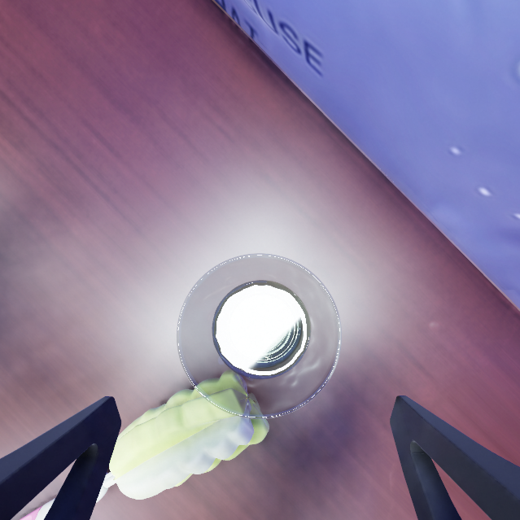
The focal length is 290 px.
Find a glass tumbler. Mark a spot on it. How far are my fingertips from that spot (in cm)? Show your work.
Where the fingertips would meet: pixel (257, 409), depth ≈ 10.7 cm
Glass tumbler: pixel (279, 315), depth ≈ 19.6 cm
Forward = object depth − fingertip depth = 19.6 − 10.7 = 8.9 cm
Right of the fingertips ≈ 1.0 cm
Down from the fingertips ≈ -3.0 cm
Distance = √(forward² + right² + down²) = √(8.9² + 1.0² + (-3.0)²) = 9.4 cm
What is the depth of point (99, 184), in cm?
23.3
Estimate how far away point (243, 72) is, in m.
0.238
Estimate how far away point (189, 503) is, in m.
0.228
